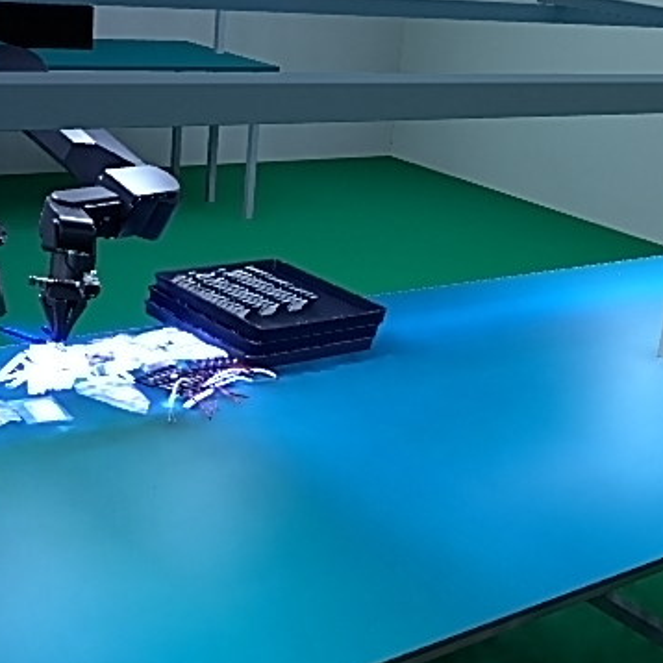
Looking at this photo, is the surface at 115,187 farther from the camera than the stacked tray at 343,312? Write 1 for yes and 0 for no.
Answer: 0
Looking at this photo, is the surface at 478,78 farther from the camera than the surface at 143,178? Write 1 for yes and 0 for no.
Answer: 0
Looking at this photo, is the surface at 204,271 farther from the camera than the surface at 434,80? Write 1 for yes and 0 for no.
Answer: 1
